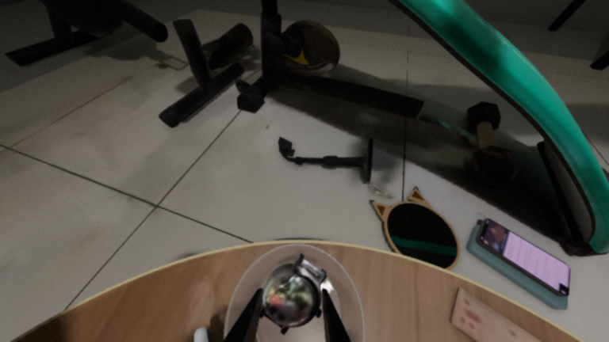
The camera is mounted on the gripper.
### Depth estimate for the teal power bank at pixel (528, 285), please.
35.3 cm

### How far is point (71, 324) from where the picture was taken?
11.4 cm

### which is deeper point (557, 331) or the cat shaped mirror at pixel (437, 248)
the cat shaped mirror at pixel (437, 248)

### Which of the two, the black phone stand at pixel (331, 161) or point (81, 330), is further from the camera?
the black phone stand at pixel (331, 161)

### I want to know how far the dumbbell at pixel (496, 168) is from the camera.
45.5 cm

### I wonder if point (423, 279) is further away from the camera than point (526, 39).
no

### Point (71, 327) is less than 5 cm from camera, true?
no

